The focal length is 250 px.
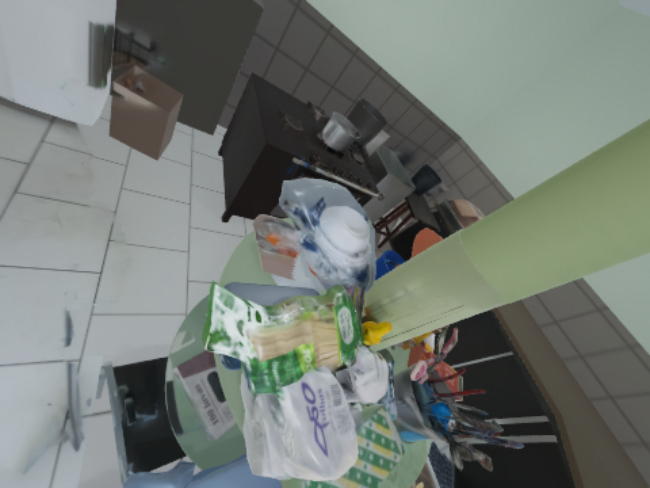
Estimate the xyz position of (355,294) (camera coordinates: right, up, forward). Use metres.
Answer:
(0.054, -0.091, 0.458)

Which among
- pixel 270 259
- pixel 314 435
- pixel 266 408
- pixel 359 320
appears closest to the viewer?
pixel 314 435

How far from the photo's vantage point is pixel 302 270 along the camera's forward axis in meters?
0.459

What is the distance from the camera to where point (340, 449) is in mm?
308

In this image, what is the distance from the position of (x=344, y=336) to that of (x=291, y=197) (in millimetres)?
233

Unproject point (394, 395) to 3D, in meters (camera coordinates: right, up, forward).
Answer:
(0.133, -0.289, 0.497)

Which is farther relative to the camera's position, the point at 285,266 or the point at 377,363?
the point at 285,266

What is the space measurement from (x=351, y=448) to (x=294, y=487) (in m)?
0.085

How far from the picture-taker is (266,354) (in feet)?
0.981

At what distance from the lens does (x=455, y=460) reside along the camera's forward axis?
40.3 cm

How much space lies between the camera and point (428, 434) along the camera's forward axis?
0.458 metres

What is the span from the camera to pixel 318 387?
322mm

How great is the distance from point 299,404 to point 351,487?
15.6 cm

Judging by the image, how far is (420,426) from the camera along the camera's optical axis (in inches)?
18.01

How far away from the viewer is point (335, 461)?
29.1cm

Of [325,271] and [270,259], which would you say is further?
[270,259]

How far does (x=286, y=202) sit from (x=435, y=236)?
322 mm

